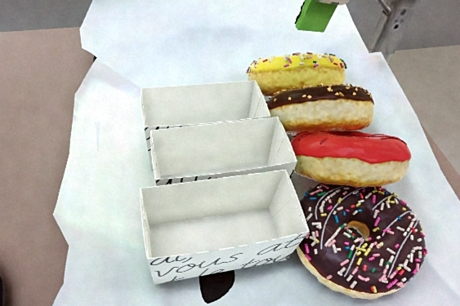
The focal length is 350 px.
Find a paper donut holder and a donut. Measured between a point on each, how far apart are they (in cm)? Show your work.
Paper donut holder: pixel (250, 227), depth ≈ 29.3 cm
Donut: pixel (337, 159), depth ≈ 25.6 cm
Offset across the image ≈ 8.2 cm
Depth offset = 29.3 − 25.6 = 3.7 cm
Total distance = √(offset across the image² + depth offset²) = √(8.2² + 3.7²) = 9.0 cm
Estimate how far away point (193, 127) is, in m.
0.286
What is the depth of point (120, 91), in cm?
37.4
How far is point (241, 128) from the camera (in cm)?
29.7
